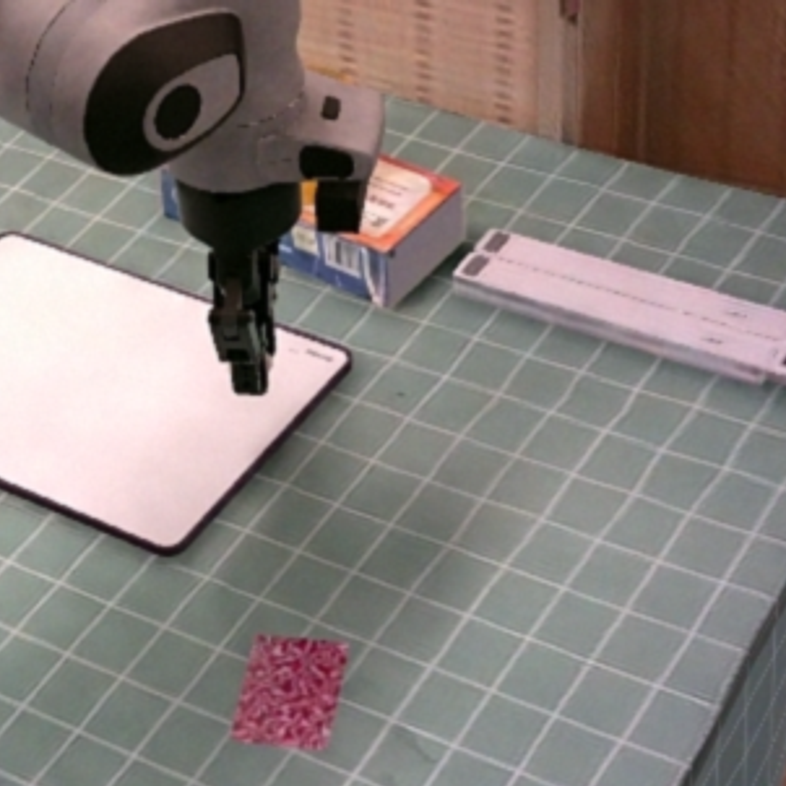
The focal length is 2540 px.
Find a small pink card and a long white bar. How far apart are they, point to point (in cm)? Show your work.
Small pink card: pixel (269, 704), depth ≈ 148.4 cm
Long white bar: pixel (550, 287), depth ≈ 172.8 cm
Difference in the image plane ≈ 32.5 cm
Depth difference = 172.8 - 148.4 = 24.4 cm
Distance = √(difference in the image plane² + depth difference²) = √(32.5² + 24.4²) = 40.6 cm
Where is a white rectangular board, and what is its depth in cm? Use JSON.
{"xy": [110, 435], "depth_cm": 166.8}
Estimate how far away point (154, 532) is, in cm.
159.4
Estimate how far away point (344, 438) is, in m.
1.657
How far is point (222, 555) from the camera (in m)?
1.583
